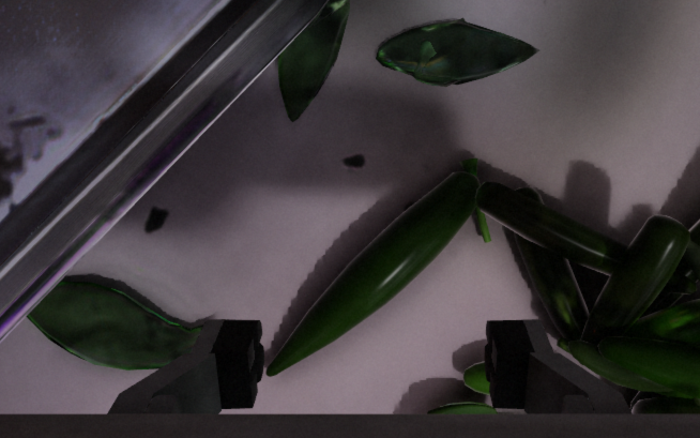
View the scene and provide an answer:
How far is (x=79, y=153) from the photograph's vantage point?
198 millimetres

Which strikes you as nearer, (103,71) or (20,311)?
(103,71)

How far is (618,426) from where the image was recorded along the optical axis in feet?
0.396

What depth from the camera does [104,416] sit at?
0.429 feet

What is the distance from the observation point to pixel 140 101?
19.7 cm

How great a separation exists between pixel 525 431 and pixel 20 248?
16.0 cm

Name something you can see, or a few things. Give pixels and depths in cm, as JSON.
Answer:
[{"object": "green chili", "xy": [412, 250], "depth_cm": 25.4}]

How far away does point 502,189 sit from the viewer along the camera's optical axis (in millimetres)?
247

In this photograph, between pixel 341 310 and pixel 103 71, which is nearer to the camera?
pixel 103 71

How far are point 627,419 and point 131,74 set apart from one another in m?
0.168

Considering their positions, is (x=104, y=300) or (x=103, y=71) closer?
(x=103, y=71)

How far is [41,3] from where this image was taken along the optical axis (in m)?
0.202

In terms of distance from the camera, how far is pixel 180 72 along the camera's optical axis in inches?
7.69

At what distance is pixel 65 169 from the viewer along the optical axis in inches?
7.82

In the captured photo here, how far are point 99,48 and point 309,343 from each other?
0.457 ft

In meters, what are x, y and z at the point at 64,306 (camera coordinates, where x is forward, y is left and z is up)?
(0.291, 0.127, -0.039)

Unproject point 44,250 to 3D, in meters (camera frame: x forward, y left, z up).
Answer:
(0.213, 0.100, -0.010)

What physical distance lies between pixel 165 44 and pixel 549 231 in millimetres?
158
